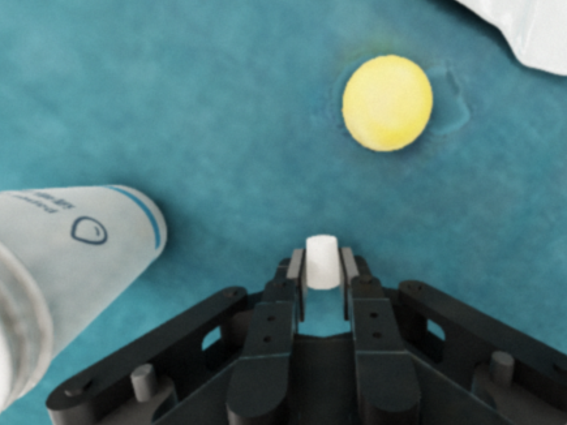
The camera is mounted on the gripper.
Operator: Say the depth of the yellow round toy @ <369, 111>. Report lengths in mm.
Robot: Close to 133 millimetres.
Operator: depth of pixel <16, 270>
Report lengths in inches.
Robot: I'd estimate 3.7 inches.
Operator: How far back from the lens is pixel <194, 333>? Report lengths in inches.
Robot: Depth: 3.6 inches.
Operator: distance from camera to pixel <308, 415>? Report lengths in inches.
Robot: Around 2.3 inches.
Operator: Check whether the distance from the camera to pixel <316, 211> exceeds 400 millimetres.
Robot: no
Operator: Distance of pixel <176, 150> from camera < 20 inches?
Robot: yes
